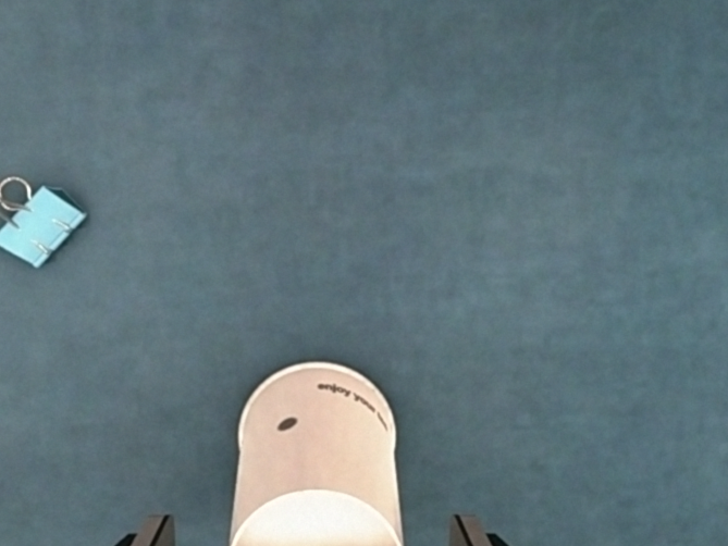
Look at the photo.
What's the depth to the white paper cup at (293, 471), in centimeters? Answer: 14.6 cm
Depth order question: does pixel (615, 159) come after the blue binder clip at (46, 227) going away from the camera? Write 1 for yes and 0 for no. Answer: 1
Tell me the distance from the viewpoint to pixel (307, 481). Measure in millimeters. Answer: 141 mm
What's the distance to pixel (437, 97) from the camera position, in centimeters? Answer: 21.4 cm
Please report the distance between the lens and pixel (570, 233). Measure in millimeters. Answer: 227 mm
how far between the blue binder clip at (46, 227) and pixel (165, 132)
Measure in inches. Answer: 2.6 in
